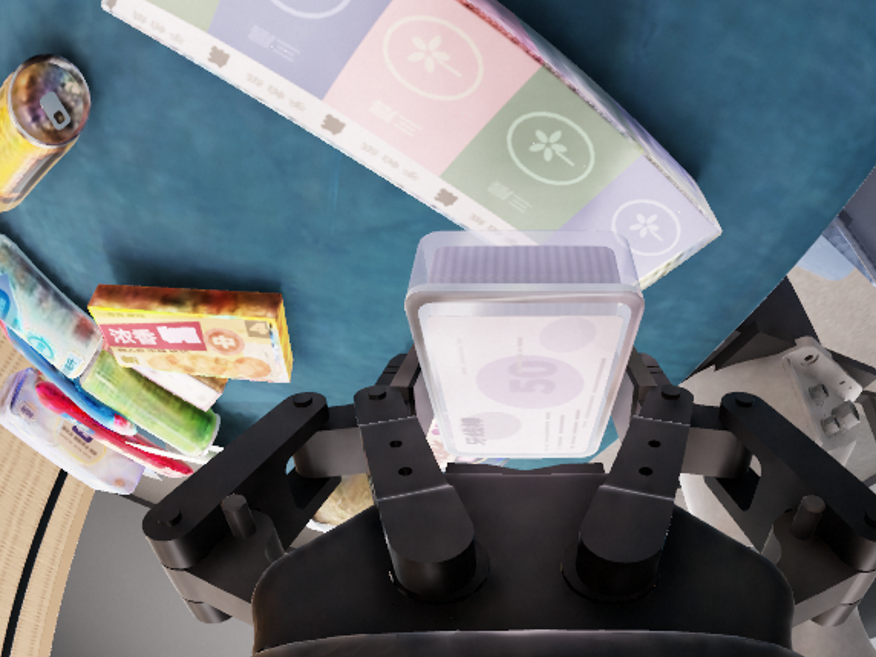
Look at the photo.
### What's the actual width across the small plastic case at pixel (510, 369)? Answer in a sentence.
It measures about 57 mm.

